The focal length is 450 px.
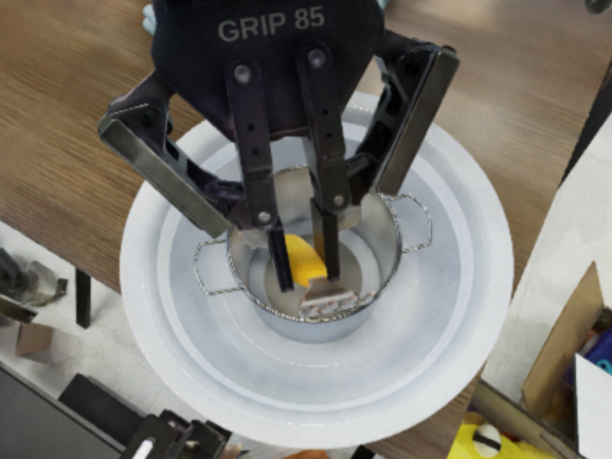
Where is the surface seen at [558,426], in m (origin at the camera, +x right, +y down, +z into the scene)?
(0.482, 0.380, 0.857)

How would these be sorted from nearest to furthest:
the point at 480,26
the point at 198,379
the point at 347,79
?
the point at 347,79 < the point at 198,379 < the point at 480,26

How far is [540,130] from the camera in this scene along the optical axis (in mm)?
361

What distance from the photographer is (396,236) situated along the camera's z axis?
0.800 ft

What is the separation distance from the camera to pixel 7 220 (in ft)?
1.085

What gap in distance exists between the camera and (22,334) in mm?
876

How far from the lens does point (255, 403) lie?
0.211m

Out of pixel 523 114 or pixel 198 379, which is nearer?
pixel 198 379

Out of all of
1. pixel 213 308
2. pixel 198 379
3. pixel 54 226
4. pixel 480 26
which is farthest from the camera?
pixel 480 26

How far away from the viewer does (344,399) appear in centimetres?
23.1

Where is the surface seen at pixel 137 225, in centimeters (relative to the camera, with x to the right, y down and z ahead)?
(-9.5, -0.2, 24.8)

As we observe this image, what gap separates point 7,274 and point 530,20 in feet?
3.450

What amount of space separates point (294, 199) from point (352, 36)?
0.141 m

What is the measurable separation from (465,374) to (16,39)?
47.3 cm

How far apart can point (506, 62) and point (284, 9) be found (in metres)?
0.308

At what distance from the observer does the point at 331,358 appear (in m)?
0.274

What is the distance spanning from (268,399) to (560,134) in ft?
0.994

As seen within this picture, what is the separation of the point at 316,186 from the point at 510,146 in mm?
222

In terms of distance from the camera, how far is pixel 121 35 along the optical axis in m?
0.417

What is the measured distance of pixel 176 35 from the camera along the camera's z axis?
14.8 centimetres

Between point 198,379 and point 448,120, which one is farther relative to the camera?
point 448,120

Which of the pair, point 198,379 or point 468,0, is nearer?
point 198,379

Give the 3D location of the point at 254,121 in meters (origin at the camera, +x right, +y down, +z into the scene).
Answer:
(-0.019, -0.038, 0.161)
